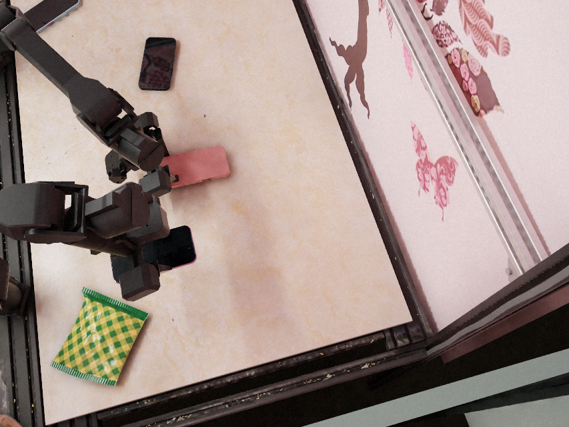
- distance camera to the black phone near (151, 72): 1231 mm
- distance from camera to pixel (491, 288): 789 mm
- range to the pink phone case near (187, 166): 1118 mm
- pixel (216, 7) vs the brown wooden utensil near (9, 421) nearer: the brown wooden utensil near (9, 421)
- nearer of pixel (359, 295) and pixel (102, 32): pixel (359, 295)
